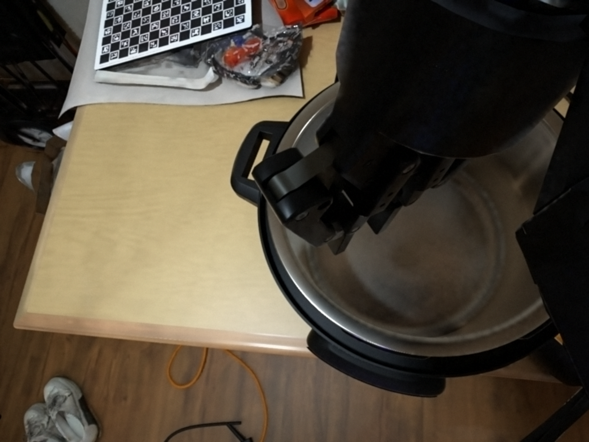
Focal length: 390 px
The picture puts the surface at (34, 182) at a depth of 160.8 cm.
Of the two, the surface at (484, 369) and the surface at (528, 71), the one nearest the camera is the surface at (528, 71).
The camera sees the crumpled plastic packet at (240, 61) at a depth of 62.2 cm.
